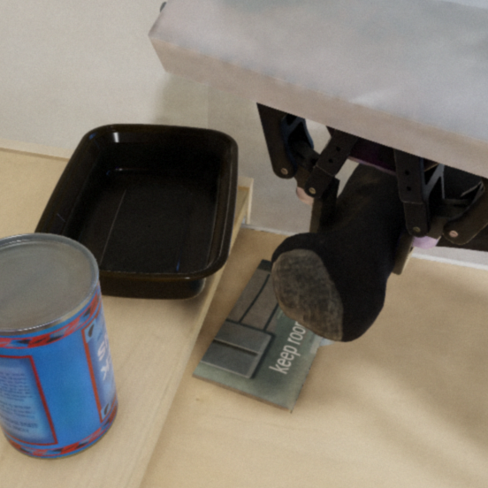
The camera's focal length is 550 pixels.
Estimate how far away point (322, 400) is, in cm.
41.0
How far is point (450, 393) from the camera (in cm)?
41.8
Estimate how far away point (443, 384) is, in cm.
42.4
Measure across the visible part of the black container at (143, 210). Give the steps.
True span ≈ 15.2 cm
Endpoints: (47, 202), (234, 219)
Span in pixels = √((234 - 47)² + (219 - 202)²) = 188 px
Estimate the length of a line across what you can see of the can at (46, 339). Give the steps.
True span ≈ 13.1 cm
Endpoints: (1, 238), (93, 445)
Span in pixels = √((93 - 1)² + (445 - 238)²) = 227 px
